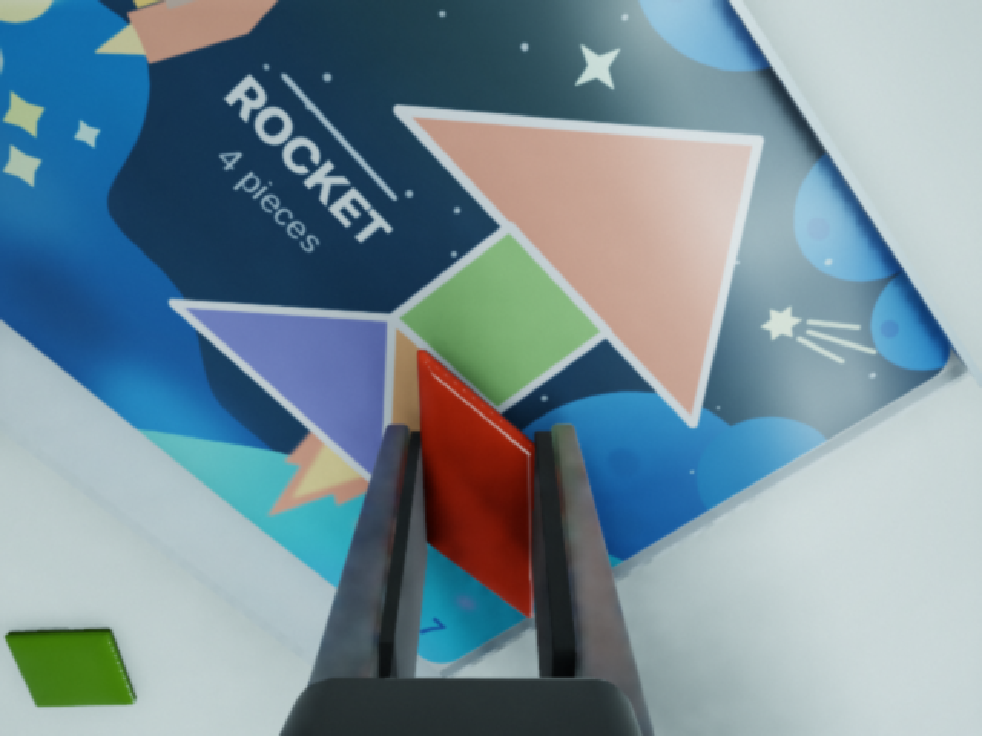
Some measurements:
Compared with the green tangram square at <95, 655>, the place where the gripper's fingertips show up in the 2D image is higher.
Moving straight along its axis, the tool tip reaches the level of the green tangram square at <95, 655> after 4 cm.
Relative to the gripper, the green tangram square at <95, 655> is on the left.
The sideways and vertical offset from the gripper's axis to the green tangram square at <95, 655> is 11 cm left and 9 cm down.
